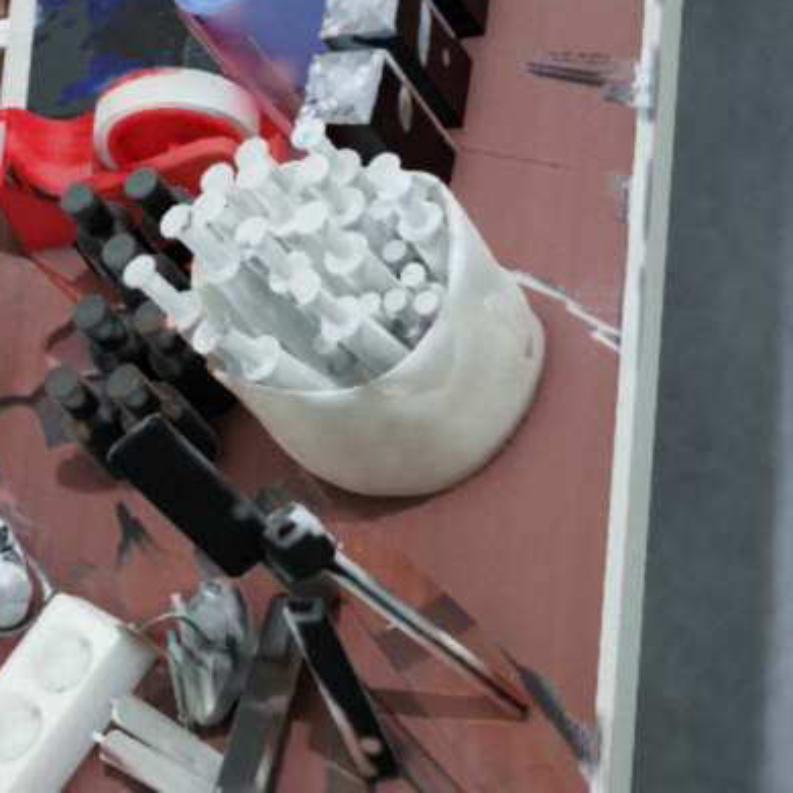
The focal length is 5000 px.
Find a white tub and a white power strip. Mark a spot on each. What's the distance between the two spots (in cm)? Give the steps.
White tub: pixel (448, 409), depth ≈ 259.2 cm
White power strip: pixel (51, 678), depth ≈ 267.1 cm
Gap across the image ≈ 25.3 cm
Depth gap = 267.1 - 259.2 = 7.9 cm
Total distance = √(gap across the image² + depth gap²) = √(25.3² + 7.9²) = 26.5 cm
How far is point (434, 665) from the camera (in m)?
2.592
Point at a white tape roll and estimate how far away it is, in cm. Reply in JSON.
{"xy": [169, 100], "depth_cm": 273.0}
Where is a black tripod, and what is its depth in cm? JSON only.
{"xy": [310, 582], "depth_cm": 257.6}
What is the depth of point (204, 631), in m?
2.624
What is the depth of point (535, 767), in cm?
253.4
